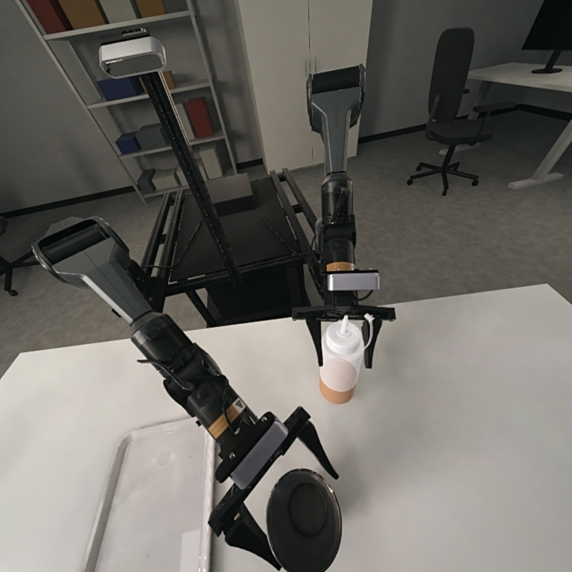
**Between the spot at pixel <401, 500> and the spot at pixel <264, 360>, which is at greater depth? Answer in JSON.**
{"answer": "spot at pixel <264, 360>"}

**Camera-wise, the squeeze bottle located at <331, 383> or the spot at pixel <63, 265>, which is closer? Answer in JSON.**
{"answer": "spot at pixel <63, 265>"}

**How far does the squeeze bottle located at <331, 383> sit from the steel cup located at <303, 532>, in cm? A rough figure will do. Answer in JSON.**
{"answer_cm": 21}

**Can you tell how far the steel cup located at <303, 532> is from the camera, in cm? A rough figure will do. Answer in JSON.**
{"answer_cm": 33}

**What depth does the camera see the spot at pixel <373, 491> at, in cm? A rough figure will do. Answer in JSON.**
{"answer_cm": 35}

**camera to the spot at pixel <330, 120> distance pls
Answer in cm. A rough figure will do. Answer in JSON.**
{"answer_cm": 37}

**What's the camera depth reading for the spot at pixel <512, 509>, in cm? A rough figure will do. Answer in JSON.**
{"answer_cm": 32}

